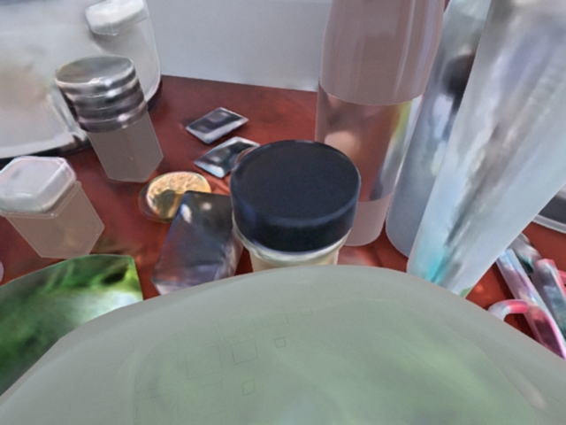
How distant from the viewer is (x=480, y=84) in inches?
5.24

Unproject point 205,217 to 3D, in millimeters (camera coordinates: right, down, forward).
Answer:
(-54, 3, 227)

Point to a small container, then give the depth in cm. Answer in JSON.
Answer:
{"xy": [112, 96], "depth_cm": 25.1}

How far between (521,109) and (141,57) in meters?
0.386

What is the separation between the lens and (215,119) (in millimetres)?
388

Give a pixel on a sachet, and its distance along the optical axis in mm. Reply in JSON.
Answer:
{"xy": [225, 122], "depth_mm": 382}

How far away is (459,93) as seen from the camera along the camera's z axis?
16.4cm

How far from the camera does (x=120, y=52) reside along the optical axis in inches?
13.44

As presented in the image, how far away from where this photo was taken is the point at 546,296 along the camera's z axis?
0.215 meters

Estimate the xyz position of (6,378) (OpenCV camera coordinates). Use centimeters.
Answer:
(-14.5, 8.7, 16.9)

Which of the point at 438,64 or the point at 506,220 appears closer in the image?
the point at 506,220

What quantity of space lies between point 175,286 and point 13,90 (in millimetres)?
250

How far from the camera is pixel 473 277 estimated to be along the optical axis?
0.571 feet

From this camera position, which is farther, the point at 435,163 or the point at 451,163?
the point at 435,163

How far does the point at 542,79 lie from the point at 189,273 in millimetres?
190

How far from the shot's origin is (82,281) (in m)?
0.212

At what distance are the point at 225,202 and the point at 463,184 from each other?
15.5cm

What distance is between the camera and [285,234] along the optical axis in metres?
0.141

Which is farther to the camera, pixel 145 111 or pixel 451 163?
pixel 145 111

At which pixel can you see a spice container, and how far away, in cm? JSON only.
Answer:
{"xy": [53, 220], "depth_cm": 21.8}
